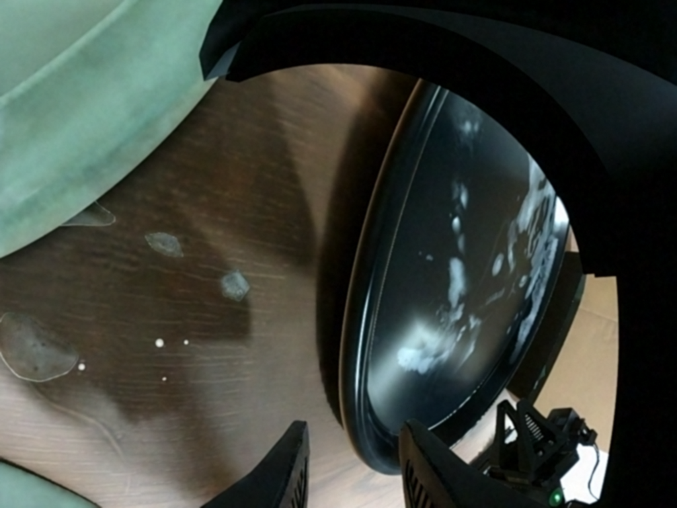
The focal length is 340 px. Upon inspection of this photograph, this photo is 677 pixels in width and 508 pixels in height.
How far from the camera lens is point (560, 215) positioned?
1.093 ft

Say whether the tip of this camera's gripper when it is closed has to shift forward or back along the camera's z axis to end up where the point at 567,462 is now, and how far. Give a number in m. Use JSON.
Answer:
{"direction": "forward", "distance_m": 0.157}

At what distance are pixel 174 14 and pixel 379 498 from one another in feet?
1.140

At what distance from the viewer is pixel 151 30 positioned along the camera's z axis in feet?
0.157

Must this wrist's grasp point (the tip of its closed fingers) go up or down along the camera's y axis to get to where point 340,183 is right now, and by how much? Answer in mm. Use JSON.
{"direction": "up", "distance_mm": 82}

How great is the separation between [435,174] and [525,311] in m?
0.290

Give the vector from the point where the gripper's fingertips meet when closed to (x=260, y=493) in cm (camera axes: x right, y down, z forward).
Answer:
(-2.0, -1.2, -4.4)

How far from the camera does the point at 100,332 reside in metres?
0.076

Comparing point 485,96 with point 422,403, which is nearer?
point 485,96

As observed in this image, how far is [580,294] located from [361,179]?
0.645 m

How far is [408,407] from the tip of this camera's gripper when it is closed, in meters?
0.129

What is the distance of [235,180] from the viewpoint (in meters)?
0.093

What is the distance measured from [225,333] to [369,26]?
10.5 cm

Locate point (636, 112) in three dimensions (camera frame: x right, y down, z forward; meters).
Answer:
(0.017, -0.008, 0.013)

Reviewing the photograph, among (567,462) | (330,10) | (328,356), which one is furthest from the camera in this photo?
(567,462)

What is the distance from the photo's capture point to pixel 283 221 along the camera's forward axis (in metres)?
0.108

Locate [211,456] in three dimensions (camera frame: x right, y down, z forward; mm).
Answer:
(-52, 82, 114)

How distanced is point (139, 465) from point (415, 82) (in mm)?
190

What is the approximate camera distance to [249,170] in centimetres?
9.5

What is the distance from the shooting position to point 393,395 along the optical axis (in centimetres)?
18.7

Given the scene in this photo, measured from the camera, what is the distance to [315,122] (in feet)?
0.344

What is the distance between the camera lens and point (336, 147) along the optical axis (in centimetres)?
11.3

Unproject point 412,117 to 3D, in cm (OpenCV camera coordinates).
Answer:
(2.5, -4.5, 10.3)

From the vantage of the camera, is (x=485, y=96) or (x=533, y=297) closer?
(x=485, y=96)

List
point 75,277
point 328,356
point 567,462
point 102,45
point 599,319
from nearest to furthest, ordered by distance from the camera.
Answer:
point 102,45 < point 75,277 < point 328,356 < point 567,462 < point 599,319

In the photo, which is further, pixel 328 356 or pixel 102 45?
pixel 328 356

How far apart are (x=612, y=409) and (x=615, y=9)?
4.071 ft
